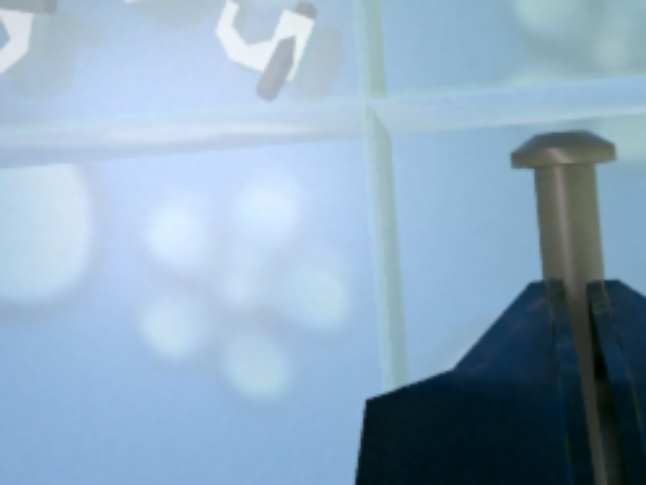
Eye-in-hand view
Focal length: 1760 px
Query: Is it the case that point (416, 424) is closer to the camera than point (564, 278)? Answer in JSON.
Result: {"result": true}
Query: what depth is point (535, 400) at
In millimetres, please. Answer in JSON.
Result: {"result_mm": 99}
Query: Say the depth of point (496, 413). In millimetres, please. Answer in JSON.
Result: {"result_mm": 98}
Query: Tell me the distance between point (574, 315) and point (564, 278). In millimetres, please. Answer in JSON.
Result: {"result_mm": 3}
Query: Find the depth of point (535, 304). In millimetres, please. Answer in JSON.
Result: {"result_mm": 123}
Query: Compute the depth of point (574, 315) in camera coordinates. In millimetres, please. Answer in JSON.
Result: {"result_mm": 131}
